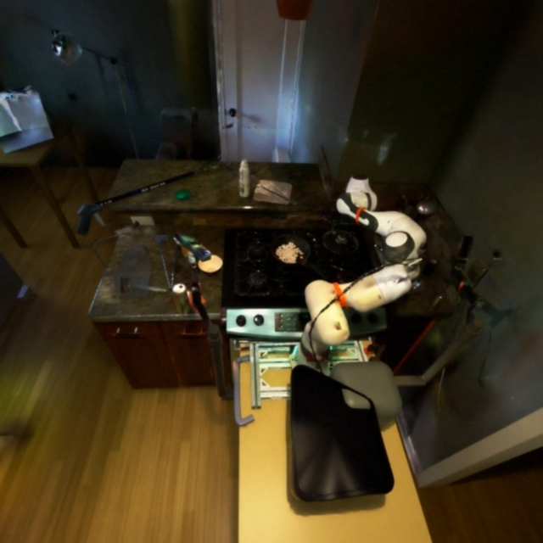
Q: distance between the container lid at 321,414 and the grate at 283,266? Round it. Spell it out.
Seventy-four centimetres.
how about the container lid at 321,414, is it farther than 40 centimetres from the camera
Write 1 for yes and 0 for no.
1
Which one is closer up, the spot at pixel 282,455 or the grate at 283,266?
The spot at pixel 282,455.
